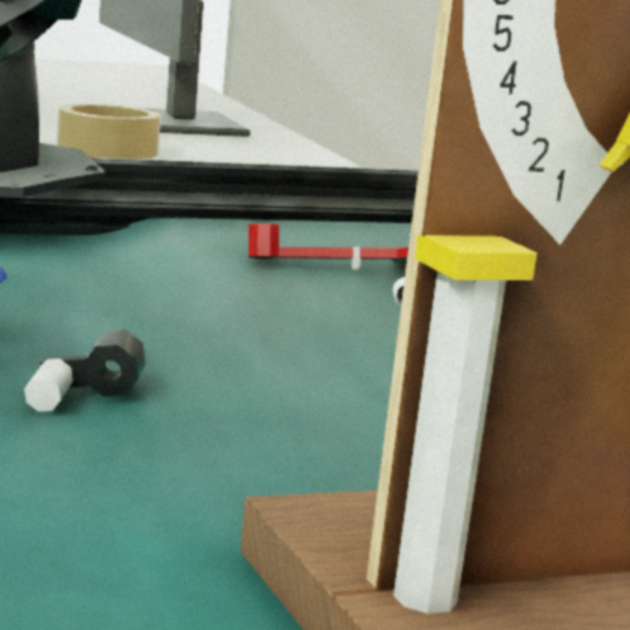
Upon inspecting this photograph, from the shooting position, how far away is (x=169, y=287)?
78.8 centimetres

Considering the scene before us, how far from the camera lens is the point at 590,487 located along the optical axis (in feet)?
1.352

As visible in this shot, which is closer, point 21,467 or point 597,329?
point 597,329

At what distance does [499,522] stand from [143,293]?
0.399m

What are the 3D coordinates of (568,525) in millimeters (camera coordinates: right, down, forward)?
(72, 60, 413)

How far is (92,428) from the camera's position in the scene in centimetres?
55.7

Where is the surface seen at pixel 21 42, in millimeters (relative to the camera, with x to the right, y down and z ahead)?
(-134, -124, 666)

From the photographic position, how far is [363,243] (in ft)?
3.035

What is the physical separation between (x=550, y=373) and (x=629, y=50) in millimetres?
85

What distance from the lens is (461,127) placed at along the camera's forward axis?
0.365 m

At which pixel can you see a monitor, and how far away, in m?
(163, 2), 1.476 m

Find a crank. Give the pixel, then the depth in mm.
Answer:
(71, 376), 590 mm

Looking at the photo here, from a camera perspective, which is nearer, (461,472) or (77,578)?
(461,472)

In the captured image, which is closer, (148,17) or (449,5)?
(449,5)

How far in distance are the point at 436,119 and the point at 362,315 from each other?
16.04 inches

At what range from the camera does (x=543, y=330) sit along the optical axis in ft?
1.284

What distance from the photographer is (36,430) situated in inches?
21.60

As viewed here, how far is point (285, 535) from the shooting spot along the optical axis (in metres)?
0.424

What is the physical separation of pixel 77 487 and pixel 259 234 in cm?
38.0
